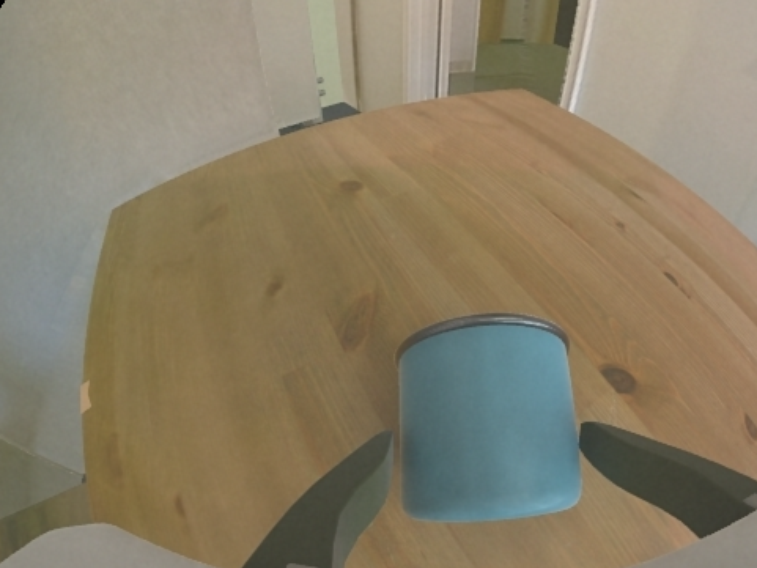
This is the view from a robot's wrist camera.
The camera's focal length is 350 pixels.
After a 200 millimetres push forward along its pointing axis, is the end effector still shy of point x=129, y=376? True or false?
False.
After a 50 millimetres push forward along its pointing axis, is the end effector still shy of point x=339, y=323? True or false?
True.
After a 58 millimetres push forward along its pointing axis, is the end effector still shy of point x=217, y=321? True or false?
True.
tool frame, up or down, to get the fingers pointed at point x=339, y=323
To aim directly at point x=339, y=323, the end effector must shift, in its own frame, up.
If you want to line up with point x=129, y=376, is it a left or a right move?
I'm going with left.
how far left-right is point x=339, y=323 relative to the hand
8.7 centimetres to the left, more or less.
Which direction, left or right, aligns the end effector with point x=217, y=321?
left
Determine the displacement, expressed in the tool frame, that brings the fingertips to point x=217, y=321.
It's 18.8 centimetres to the left, 4.4 centimetres up and 10.2 centimetres forward in the gripper's frame.
